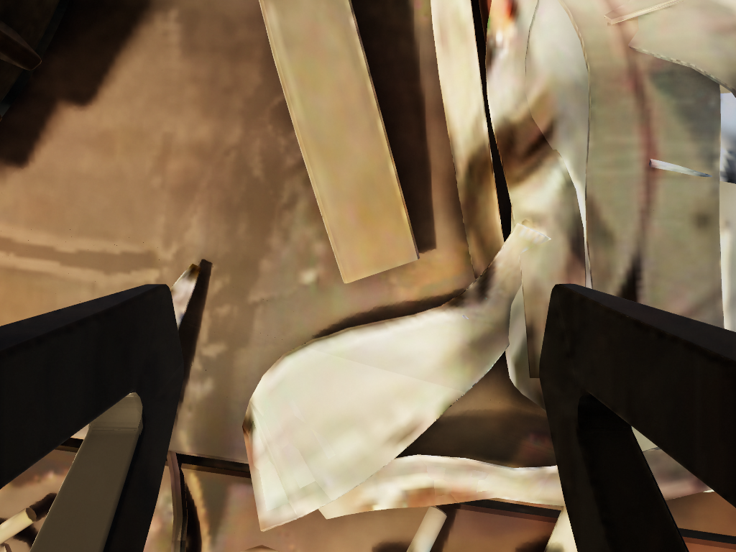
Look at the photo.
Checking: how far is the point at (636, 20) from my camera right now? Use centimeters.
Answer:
12.1 centimeters.
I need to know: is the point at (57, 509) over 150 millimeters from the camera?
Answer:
No.
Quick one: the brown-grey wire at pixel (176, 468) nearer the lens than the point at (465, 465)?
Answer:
No.
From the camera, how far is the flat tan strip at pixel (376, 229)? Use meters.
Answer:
0.148 meters.
